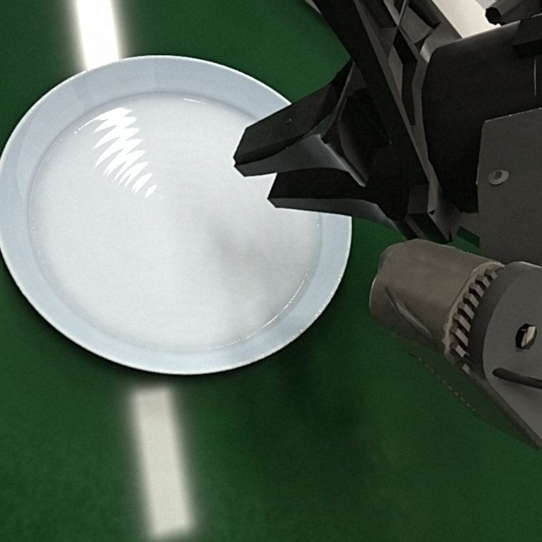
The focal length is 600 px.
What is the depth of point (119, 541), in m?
0.266
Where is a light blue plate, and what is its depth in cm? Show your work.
Location: (137, 231)
Endpoints: (87, 69), (244, 364)
Size in the image = √((244 − 87)² + (364 − 69)²) = 334 px
Actual size ≈ 17.8 cm
Depth = focal length × actual size / size in the image = 600 × 17.8 / 334 = 32.0 cm
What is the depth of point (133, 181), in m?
0.321
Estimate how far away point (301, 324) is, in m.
0.307
